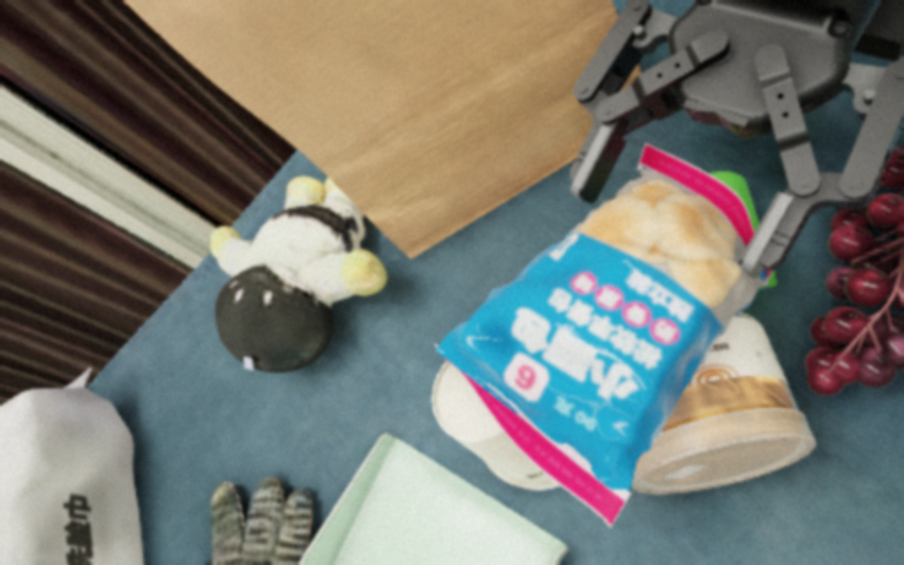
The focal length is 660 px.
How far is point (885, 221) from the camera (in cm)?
32.8
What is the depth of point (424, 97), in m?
0.391
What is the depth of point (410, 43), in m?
0.358
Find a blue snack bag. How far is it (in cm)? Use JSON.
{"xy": [613, 327], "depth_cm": 26.4}
